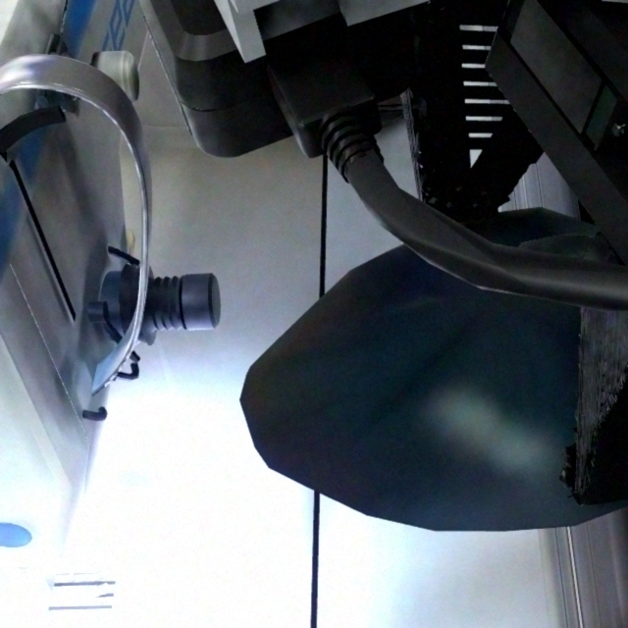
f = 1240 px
Which is closest to the camera between the point at (600, 485) and the point at (626, 91)?
=> The point at (626, 91)
Which is further off, the point at (625, 158) or the point at (285, 442)?
=> The point at (285, 442)
Find the distance between the point at (626, 91) and the point at (33, 560). (in millimeters)
=> 263mm
I'd like to know the distance between the point at (600, 485) and the point at (285, 442). (in millimeters)
=> 70mm
For this image, determine the depth of the point at (242, 26). (in millimeters)
=> 186mm
How much distance separates the camera from the point at (33, 560) in millimeters?
=> 390mm
Measure the point at (625, 158) to the point at (242, 26), straight line. (in millimeters)
=> 67mm
the depth at the point at (12, 35) in millimeters?
=> 321mm
